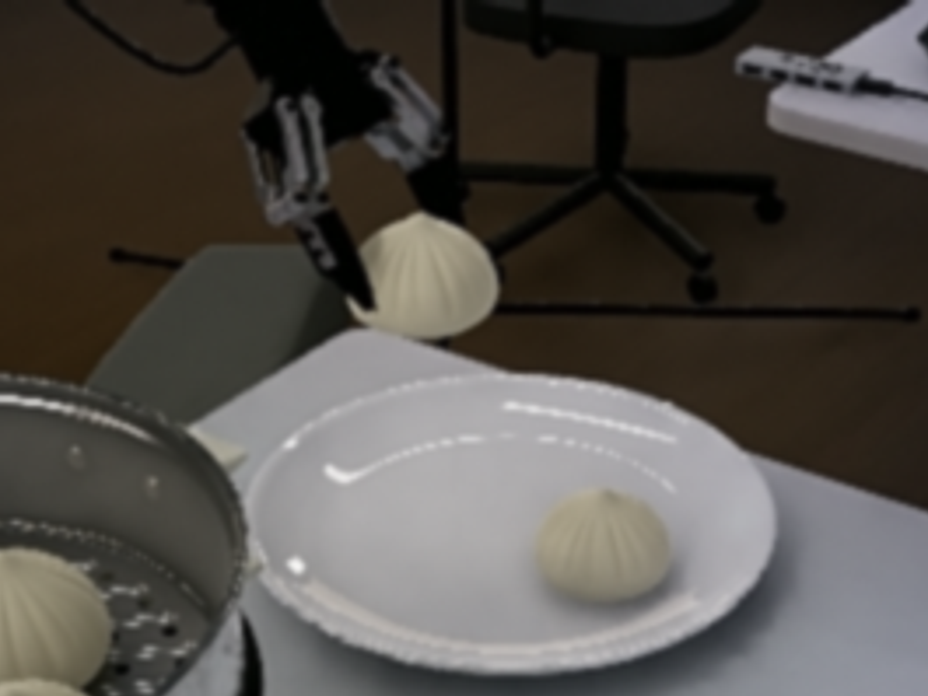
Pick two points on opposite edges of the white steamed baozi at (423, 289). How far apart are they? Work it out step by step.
Real span ≈ 6.2 cm
Opposite edges: (413, 338), (438, 220)
Apparent span = √((438 − 413)² + (338 − 220)²) = 121 px
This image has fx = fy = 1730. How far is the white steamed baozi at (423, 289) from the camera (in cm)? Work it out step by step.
Depth = focal length × real span / apparent span = 1730 × 6.2 / 121 = 88.6 cm
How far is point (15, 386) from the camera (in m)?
0.762
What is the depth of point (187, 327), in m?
2.447
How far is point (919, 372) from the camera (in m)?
2.739
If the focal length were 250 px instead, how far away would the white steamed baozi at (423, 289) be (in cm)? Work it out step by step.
Depth = focal length × real span / apparent span = 250 × 6.2 / 121 = 12.8 cm
